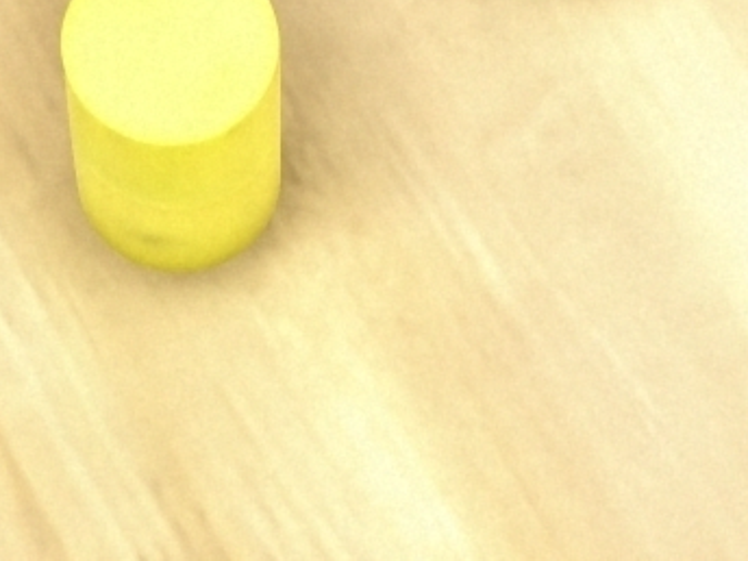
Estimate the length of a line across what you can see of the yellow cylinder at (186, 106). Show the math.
Physical span ≈ 3.7 cm
Edge pixels: (67, 106), (279, 106)
Span in the image = 279 - 67 = 212 px
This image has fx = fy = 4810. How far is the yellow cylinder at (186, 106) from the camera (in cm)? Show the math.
Depth = focal length * physical span / span in the image = 4810 * 3.7 / 212 = 83.9 cm
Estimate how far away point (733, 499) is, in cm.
88.8
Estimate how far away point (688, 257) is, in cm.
90.4
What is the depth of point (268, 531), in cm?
88.6
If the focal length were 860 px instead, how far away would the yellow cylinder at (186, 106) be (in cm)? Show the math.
Depth = focal length * physical span / span in the image = 860 * 3.7 / 212 = 15.0 cm
